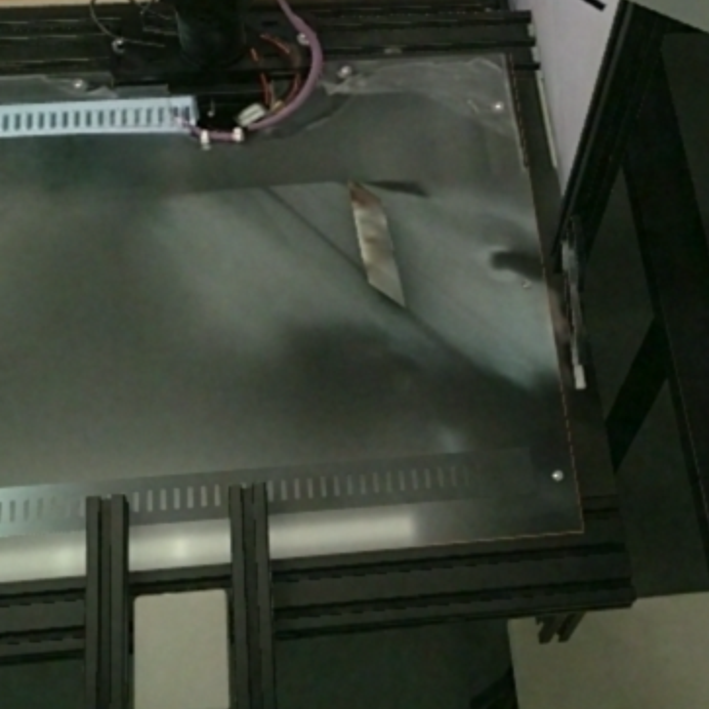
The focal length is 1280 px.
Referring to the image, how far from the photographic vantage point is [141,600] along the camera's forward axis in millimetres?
1020

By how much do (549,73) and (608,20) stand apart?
23.2 centimetres

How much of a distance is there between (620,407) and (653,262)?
0.268 metres

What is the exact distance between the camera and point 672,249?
3.997 feet

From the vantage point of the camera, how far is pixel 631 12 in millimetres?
848

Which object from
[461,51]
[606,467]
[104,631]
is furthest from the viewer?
[461,51]

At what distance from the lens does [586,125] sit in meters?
0.997

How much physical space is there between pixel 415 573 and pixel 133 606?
0.225 meters

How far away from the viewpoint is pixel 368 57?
127.7 centimetres

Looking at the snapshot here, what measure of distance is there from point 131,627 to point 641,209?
2.014 ft

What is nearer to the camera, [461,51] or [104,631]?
[104,631]

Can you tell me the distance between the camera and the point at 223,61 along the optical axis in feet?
4.049

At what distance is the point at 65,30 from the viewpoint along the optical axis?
1.286m

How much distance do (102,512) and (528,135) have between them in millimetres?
538

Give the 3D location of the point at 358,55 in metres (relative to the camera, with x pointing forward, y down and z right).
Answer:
(1.278, -0.299, 0.004)

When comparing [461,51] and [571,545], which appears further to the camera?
[461,51]

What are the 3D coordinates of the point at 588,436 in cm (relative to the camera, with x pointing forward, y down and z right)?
(110.0, 7.1, 20.3)

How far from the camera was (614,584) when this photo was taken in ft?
3.452

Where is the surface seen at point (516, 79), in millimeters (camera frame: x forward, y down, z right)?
(1268, -276, 162)

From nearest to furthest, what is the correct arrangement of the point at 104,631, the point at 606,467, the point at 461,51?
the point at 104,631
the point at 606,467
the point at 461,51

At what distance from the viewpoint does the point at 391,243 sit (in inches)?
46.26

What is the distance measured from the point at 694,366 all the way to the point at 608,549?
0.680ft

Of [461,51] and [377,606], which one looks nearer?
[377,606]
